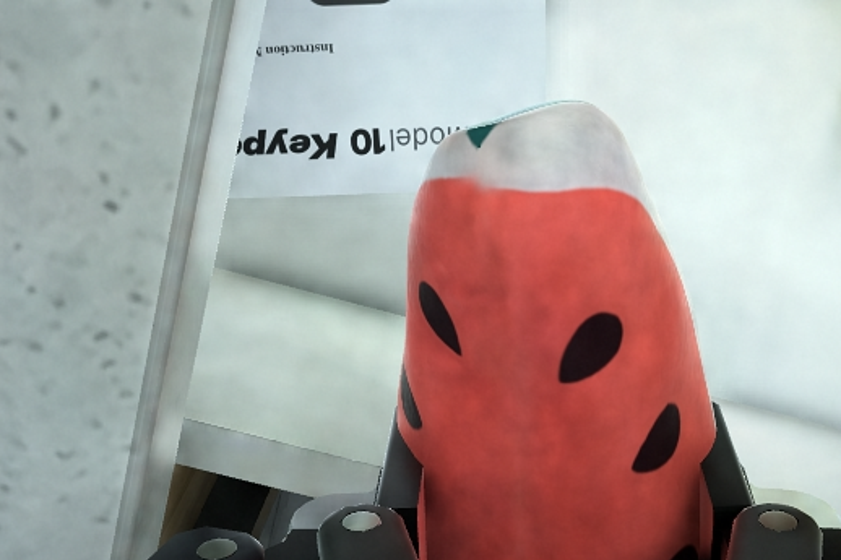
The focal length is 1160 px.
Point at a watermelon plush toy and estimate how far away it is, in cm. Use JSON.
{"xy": [556, 255], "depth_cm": 15.0}
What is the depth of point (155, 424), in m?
0.203
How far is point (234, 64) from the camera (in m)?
0.189
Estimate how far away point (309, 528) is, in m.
0.165
